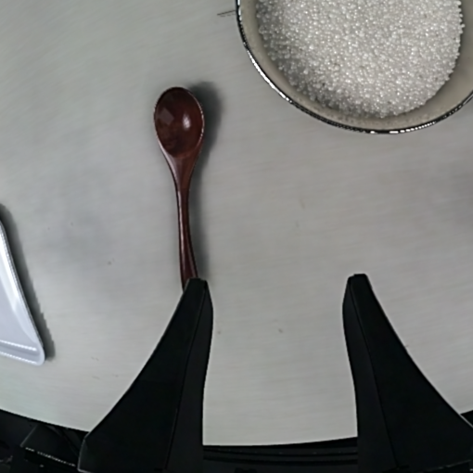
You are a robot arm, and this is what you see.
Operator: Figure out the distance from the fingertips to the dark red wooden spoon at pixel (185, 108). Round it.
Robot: ~0.16 metres.
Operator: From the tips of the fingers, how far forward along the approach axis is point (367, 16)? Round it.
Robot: ~0.13 metres.
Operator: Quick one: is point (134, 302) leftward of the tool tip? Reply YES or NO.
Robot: YES.
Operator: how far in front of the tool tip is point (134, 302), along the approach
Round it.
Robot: ~0.08 metres.
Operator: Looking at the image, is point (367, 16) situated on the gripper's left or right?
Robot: Right.
